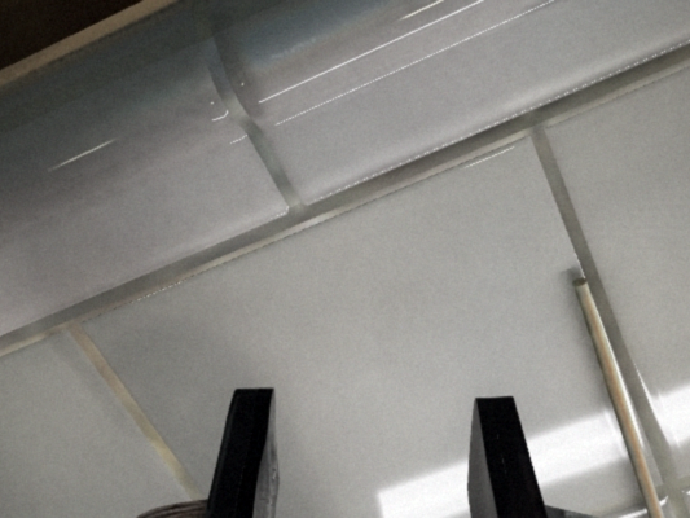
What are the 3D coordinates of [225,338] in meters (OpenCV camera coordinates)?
(-0.026, 0.017, 0.197)

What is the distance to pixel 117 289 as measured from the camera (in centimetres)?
19.3

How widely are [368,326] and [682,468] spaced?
86mm

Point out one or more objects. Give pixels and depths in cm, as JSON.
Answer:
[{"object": "thin wooden chopstick", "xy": [585, 306], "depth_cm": 18.9}]

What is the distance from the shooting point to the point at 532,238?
0.608 ft

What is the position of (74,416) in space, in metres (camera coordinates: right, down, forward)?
(-0.062, 0.036, 0.208)

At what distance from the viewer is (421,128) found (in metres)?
0.17

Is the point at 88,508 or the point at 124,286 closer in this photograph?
the point at 124,286

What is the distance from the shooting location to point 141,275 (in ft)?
0.62

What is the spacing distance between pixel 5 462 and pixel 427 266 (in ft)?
0.36

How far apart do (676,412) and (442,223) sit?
0.07 metres

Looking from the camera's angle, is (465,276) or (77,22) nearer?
(465,276)

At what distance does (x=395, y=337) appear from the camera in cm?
19.7

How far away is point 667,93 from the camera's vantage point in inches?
6.72

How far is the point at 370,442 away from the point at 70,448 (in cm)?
7.0

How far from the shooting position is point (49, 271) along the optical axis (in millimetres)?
190

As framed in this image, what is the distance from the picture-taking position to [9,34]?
34.2cm

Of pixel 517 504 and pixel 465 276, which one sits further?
pixel 465 276
